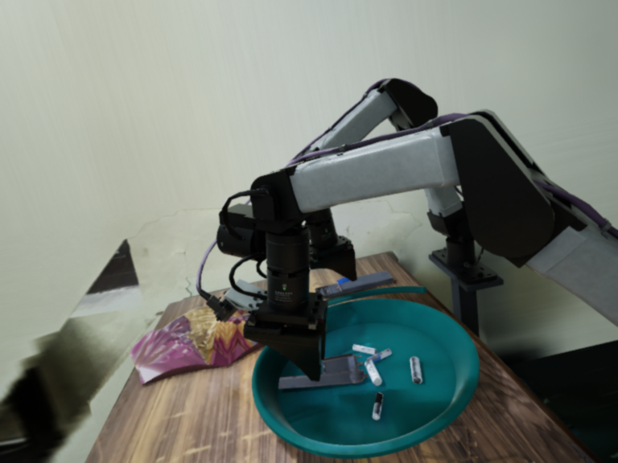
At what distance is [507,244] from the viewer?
32.5 centimetres

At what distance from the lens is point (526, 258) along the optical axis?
333 mm

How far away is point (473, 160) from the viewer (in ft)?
1.036

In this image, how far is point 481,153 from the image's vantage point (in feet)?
1.020

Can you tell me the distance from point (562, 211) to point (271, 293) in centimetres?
33.3

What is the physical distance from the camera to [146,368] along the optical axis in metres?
0.753

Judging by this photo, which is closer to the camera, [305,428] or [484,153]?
[484,153]

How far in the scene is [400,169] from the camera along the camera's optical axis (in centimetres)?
37.1

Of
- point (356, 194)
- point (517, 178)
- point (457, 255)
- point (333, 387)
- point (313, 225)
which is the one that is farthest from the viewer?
point (457, 255)

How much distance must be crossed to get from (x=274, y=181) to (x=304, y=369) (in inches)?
10.21

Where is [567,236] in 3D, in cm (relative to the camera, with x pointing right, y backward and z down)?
(20.9, -31.2, 0.4)

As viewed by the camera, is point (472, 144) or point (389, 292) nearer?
point (472, 144)

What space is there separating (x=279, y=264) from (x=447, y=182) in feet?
0.751

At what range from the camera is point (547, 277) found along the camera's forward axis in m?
0.335

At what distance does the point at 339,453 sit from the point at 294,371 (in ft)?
0.740

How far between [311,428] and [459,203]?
0.552 metres

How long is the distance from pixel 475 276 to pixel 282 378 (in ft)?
1.552

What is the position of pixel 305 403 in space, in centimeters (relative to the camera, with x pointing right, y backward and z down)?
(-0.6, -59.2, 26.4)

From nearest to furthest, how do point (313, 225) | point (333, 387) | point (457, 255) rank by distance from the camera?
point (333, 387) < point (313, 225) < point (457, 255)

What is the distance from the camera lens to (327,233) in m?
0.781

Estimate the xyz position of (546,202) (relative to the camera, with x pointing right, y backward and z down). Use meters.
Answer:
(0.185, -0.300, -0.022)

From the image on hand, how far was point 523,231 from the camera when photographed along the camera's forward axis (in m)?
0.315

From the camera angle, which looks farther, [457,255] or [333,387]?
[457,255]
